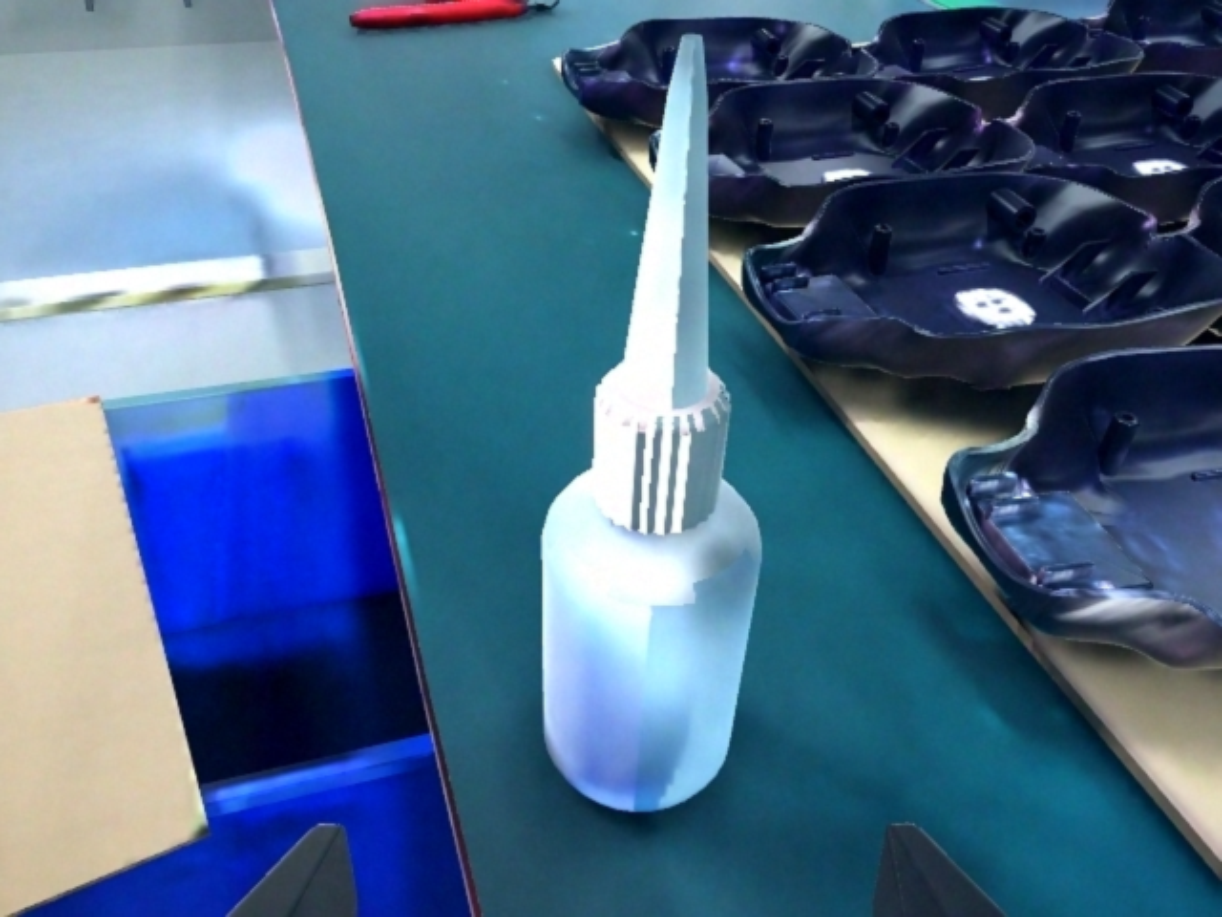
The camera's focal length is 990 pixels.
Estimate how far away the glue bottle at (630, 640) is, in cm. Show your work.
True size ≈ 3.1 cm
Edges: (542, 633), (744, 651)
Size in the image = √((744 − 542)² + (651 − 633)²) = 203 px
Depth = focal length × true size ÷ size in the image = 990 × 3.1 ÷ 203 = 15.1 cm
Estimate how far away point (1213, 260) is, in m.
0.270
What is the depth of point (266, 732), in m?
0.928
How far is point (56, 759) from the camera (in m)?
0.585
